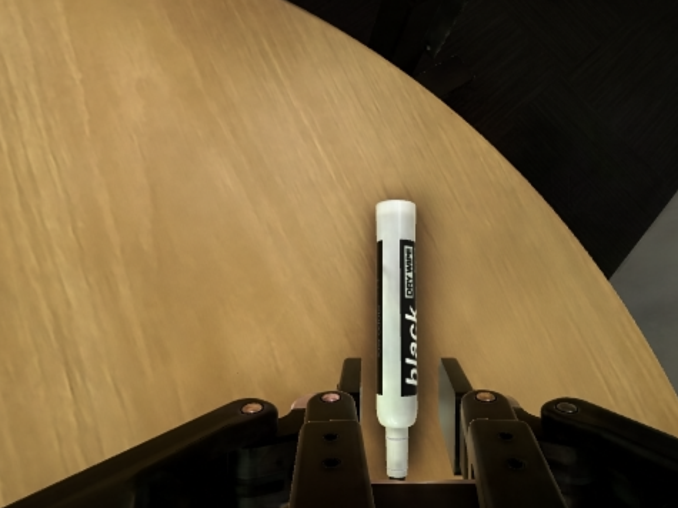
how far till the fingertips are even with the white marker seen at (396, 276)
Give it in millimeters. 26 millimeters.
Tell me the sideways offset of the spot at (604, 337) relative to the end effector. Give it in millimeters. Right by 106 millimeters.
How much left-right adjustment before the fingers are lined up with the spot at (364, 231)? Give it in millimeters. Left by 15 millimeters.
What is the depth gap between the gripper fingertips and the spot at (364, 231), along the approach direction only? Give it in millimeters. 45 millimeters.
how much further forward from the jaw tips to the spot at (604, 337)
Give it in millimeters. 63 millimeters.
image from the wrist: is it up or down to get on the spot at (364, 231) Up.
